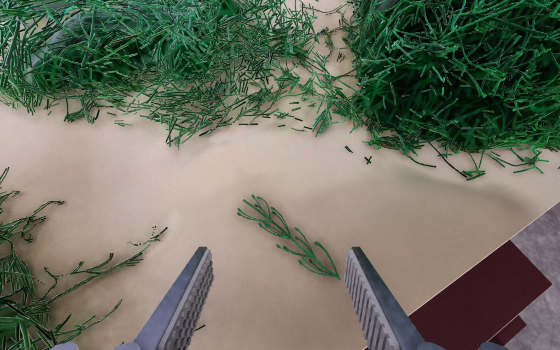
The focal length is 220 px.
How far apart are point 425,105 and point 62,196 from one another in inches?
16.15

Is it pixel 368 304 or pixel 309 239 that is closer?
pixel 368 304

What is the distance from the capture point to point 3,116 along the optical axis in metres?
0.273

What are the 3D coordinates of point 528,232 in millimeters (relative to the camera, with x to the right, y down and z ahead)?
(1139, 262, 1008)

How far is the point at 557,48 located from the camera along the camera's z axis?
235 millimetres

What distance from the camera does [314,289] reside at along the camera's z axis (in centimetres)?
19.5

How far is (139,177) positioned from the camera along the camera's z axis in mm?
240

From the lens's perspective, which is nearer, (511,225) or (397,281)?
(397,281)

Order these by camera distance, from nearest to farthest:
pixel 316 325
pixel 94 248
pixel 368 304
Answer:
1. pixel 368 304
2. pixel 316 325
3. pixel 94 248

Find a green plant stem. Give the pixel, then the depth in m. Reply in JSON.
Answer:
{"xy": [311, 255], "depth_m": 0.196}

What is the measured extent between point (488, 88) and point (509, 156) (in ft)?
0.274

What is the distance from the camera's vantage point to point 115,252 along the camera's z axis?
0.678 ft

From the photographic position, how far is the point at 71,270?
0.655 ft

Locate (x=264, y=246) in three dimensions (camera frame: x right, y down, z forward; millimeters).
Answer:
(-15, 68, 211)

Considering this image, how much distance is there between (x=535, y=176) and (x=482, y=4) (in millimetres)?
192

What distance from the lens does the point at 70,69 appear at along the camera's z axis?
28.2 centimetres

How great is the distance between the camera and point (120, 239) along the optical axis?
0.212 m

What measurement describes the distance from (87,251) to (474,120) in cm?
42.8
